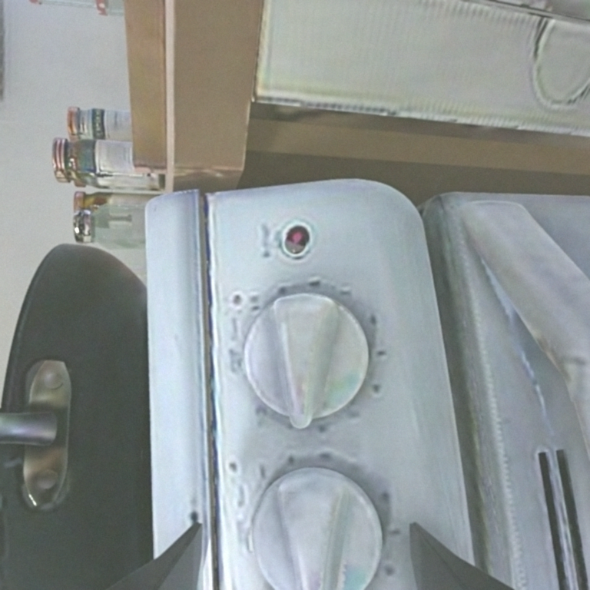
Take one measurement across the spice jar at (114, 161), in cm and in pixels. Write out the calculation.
Physical size ≈ 4.6 cm
Edges: (113, 185), (115, 141)
Size in pixels = √((115 − 113)² + (185 − 141)²) = 44 px
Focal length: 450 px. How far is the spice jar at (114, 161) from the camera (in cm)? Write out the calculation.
Distance = focal length × physical size / size in pixels = 450 × 4.6 / 44 = 47.0 cm
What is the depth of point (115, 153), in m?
0.47
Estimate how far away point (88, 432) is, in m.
0.21
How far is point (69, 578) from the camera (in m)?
0.20
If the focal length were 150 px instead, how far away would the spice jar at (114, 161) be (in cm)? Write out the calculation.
Distance = focal length × physical size / size in pixels = 150 × 4.6 / 44 = 15.7 cm
